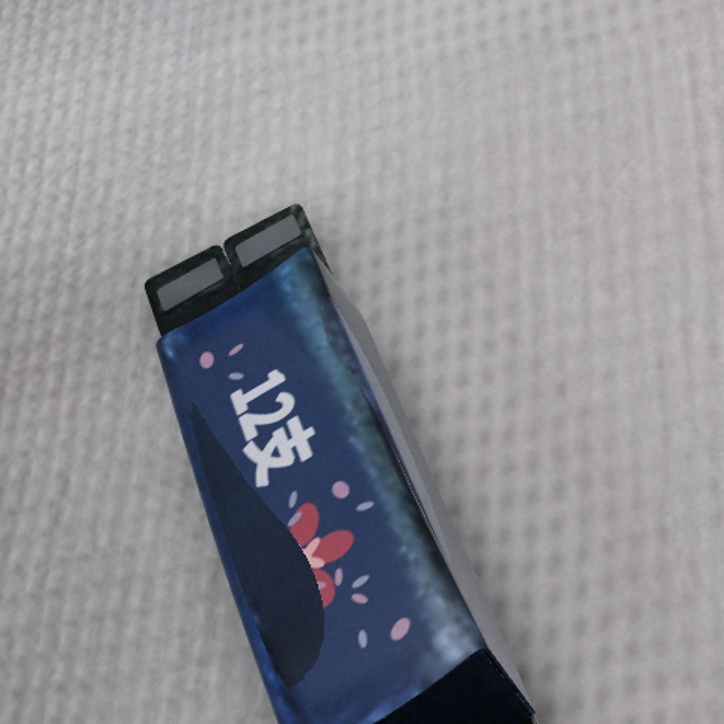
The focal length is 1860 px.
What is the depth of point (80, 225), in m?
0.698
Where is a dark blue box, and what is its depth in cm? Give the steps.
Location: (319, 484)
Endpoints: (223, 565), (432, 476)
Size in pixels = sqrt((432 - 223)^2 + (565 - 476)^2) = 227 px
Real size ≈ 6.7 cm
Distance from the camera = focal length * real size / size in pixels = 1860 * 6.7 / 227 = 54.9 cm
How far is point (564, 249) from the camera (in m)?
0.605
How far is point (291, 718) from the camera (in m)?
0.479
